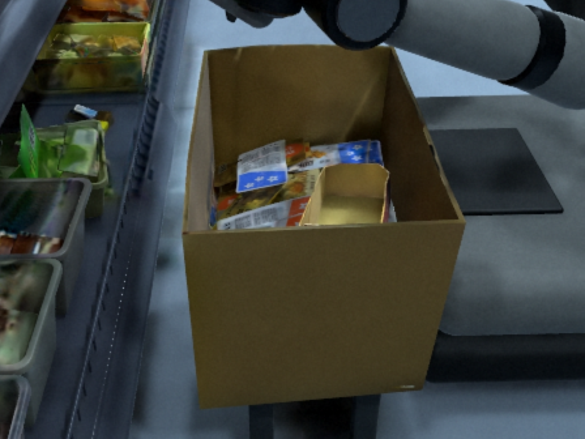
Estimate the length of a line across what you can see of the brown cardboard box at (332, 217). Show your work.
Actual size ≈ 24.4 cm
Endpoints: (181, 231), (459, 207)
Apparent size = √((459 − 181)² + (231 − 207)²) = 279 px
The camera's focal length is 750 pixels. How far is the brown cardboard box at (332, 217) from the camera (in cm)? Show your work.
Distance = focal length × actual size ÷ apparent size = 750 × 24.4 ÷ 279 = 65.6 cm
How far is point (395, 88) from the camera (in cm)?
90.3
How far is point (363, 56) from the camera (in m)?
0.933
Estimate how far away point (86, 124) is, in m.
1.102
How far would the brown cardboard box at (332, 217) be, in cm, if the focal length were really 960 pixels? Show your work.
Distance = focal length × actual size ÷ apparent size = 960 × 24.4 ÷ 279 = 84.0 cm
